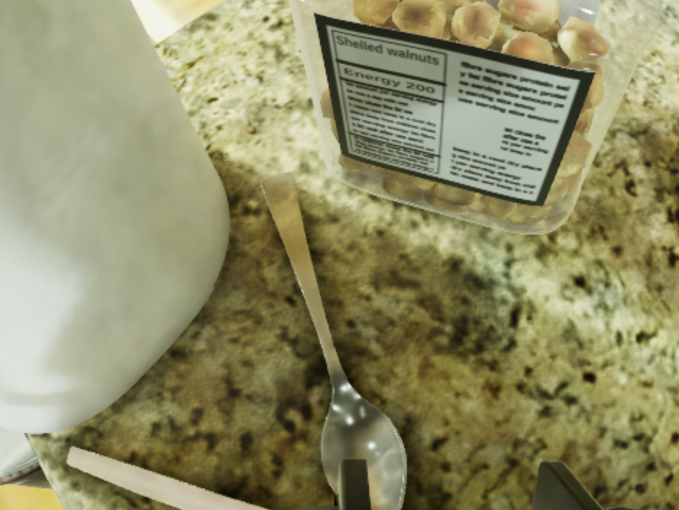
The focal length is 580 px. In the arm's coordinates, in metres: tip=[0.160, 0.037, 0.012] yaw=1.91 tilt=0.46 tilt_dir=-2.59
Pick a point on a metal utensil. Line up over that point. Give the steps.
Metal utensil: pixel (349, 432)
Spot straight below the gripper: (436, 490)
Error right in the picture ≈ -0.036 m
Error up in the picture ≈ 0.023 m
Picture right, in the arm's axes = (cos(yaw), sin(yaw)) = (cos(1.91), sin(1.91)) = (-0.333, 0.943)
Picture up, in the arm's axes = (-sin(yaw), cos(yaw)) = (-0.943, -0.333)
Move = error right · picture right + error up · picture up = -0.036 · (-0.333, 0.943) + 0.023 · (-0.943, -0.333) = (-0.010, -0.042) m
Goal = tip + move = (0.160, 0.037) + (-0.010, -0.042) = (0.150, -0.005) m
Distance to move = √((-0.010)² + (-0.042)²) = 0.043 m
Lined up already (within 0.02 m)? 0.043 ≥ 0.02, so no
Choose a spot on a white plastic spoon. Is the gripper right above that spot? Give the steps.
White plastic spoon: pixel (151, 488)
Spot straight below the gripper: (436, 490)
Error right in the picture ≈ -0.120 m
Error up in the picture ≈ -0.007 m
Picture right, in the arm's axes = (cos(yaw), sin(yaw)) = (cos(1.91), sin(1.91)) = (-0.333, 0.943)
Picture up, in the arm's axes = (-sin(yaw), cos(yaw)) = (-0.943, -0.333)
Move = error right · picture right + error up · picture up = -0.120 · (-0.333, 0.943) + (-0.007) · (-0.943, -0.333) = (0.047, -0.111) m
Goal = tip + move = (0.160, 0.037) + (0.047, -0.111) = (0.207, -0.074) m
Distance to move = √(0.047² + (-0.111)²) = 0.121 m
Lined up (within 0.02 m)? 0.121 ≥ 0.02, so no
